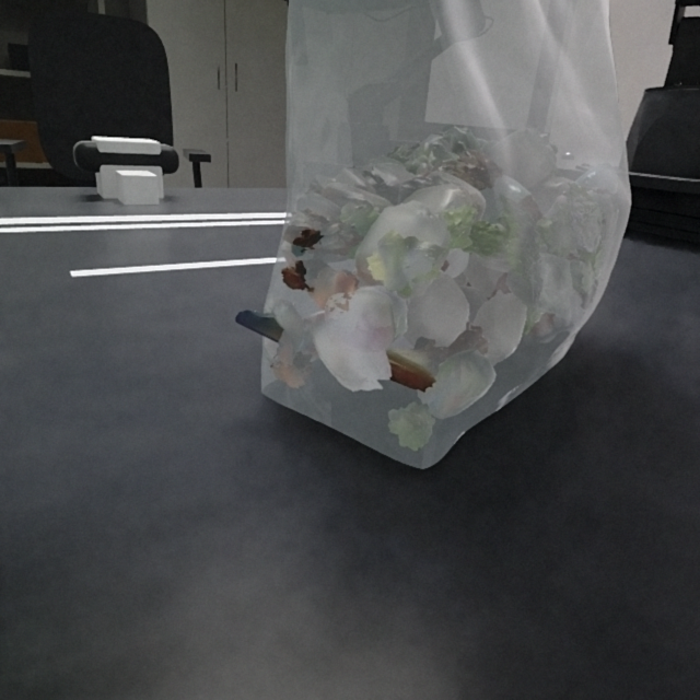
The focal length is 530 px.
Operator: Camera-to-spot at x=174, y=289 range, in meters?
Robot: 0.244 meters
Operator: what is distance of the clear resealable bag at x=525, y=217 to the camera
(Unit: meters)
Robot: 0.112 meters
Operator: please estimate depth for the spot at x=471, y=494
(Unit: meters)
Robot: 0.120 meters
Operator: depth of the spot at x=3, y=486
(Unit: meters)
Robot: 0.112 meters
